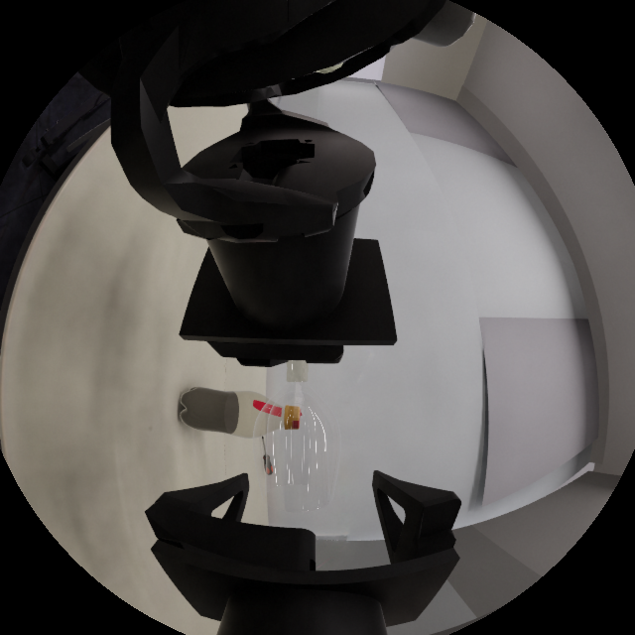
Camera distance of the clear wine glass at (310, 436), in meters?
0.140 meters
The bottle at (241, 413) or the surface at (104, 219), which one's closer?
the surface at (104, 219)
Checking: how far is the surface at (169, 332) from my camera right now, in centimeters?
24.1 centimeters
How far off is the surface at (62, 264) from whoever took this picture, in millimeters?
90 millimeters
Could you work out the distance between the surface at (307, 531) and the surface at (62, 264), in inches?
8.2 inches
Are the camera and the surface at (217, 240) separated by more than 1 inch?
yes
